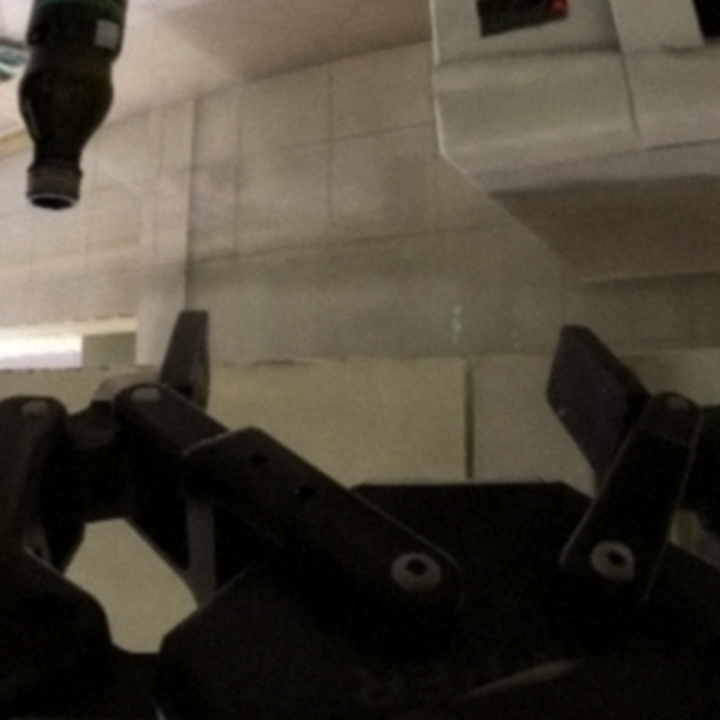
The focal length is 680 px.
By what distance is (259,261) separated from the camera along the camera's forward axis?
679 mm

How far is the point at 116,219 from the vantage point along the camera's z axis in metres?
0.759

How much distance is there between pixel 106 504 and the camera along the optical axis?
0.352 feet

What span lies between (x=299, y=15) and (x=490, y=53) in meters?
0.391

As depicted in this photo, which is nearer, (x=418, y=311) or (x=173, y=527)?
(x=173, y=527)

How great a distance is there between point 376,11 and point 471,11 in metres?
0.359

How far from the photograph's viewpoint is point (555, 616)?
0.077 metres

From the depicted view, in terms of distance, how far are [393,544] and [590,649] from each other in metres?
0.027

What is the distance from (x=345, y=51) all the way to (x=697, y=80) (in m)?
0.503

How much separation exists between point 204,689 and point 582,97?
231 millimetres

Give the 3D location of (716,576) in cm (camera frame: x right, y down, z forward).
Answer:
(5.1, 3.1, 8.5)

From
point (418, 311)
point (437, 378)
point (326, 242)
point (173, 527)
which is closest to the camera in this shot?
point (173, 527)

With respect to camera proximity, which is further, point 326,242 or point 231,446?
point 326,242

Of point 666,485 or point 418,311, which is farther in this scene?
point 418,311

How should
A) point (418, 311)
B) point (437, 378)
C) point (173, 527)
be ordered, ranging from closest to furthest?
point (173, 527) < point (437, 378) < point (418, 311)

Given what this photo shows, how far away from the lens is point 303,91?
67.3cm

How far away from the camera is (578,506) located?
3.84 inches

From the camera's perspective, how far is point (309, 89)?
0.670 metres

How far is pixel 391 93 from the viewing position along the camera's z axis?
0.631 m

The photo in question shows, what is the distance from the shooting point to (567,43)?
0.233 metres

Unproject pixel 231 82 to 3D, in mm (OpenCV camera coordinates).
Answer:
(-140, -307, 699)

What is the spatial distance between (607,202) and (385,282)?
32.8cm

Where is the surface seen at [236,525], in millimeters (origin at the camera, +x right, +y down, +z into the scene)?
(-18, 24, 96)
